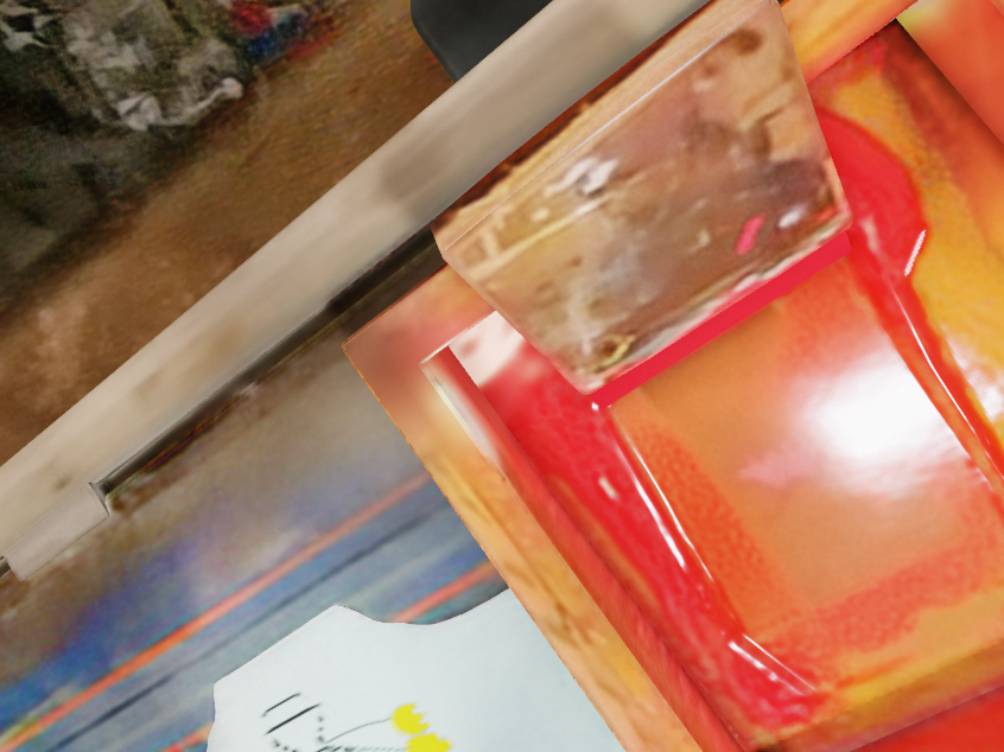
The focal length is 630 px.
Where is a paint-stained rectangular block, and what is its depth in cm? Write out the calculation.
Position in the image: (731, 148)
Endpoints: (512, 326), (811, 102)
Size in pixels = sqrt((811 - 512)**2 + (326 - 102)**2) = 374 px
True size ~ 10.2 cm
Distance = focal length * true size / size in pixels = 630 * 10.2 / 374 = 17.2 cm
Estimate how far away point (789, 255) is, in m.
0.201
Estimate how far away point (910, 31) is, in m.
0.210
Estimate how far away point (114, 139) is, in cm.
131.2
